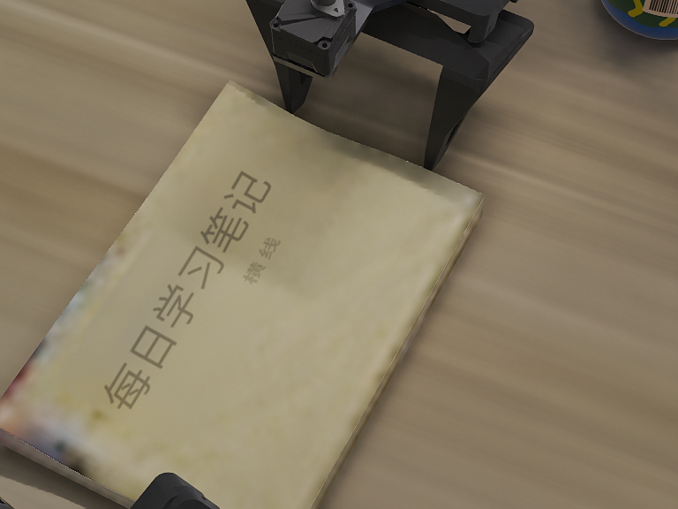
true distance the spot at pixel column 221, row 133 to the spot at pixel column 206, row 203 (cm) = 3.5
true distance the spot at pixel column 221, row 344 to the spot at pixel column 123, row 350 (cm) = 4.3
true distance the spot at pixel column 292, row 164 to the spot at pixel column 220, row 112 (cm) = 4.2
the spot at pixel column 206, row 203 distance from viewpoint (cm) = 65.1
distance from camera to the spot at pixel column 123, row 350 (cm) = 62.0
